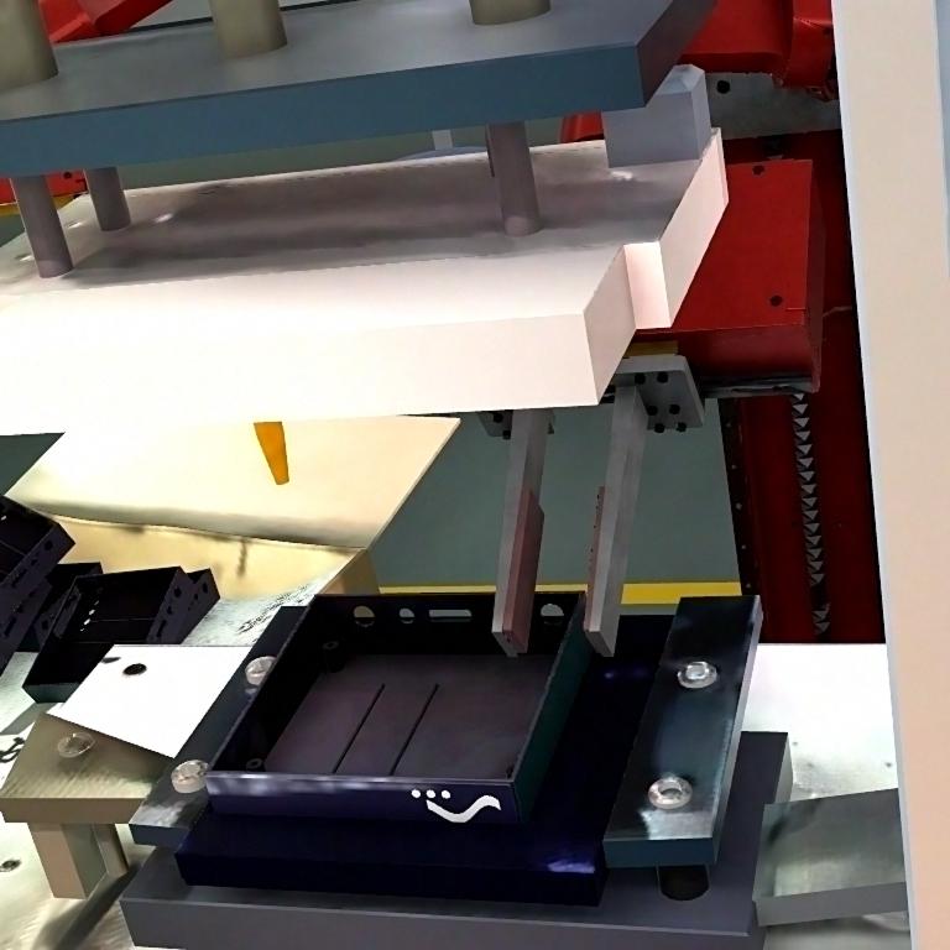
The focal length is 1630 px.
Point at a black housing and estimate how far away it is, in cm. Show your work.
Position in the image: (137, 612)
Edge pixels: (35, 658), (187, 576)
Size in the image = √((187 − 35)² + (658 − 576)²) = 173 px
Physical size ≈ 13.3 cm
Depth = focal length × physical size / size in the image = 1630 × 13.3 / 173 = 125.3 cm
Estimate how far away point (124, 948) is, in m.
0.57
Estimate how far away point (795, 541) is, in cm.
146.9
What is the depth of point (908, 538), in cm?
30.9
